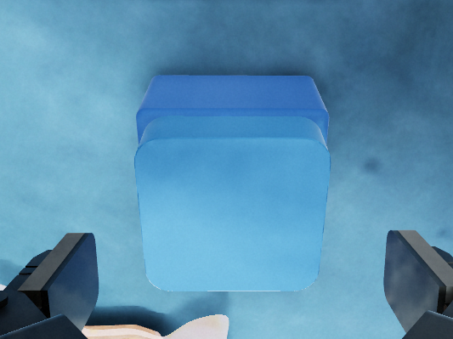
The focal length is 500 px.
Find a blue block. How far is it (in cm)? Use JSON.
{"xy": [251, 228], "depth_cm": 16.6}
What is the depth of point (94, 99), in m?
0.20
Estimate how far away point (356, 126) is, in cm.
20.8
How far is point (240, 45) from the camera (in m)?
0.19
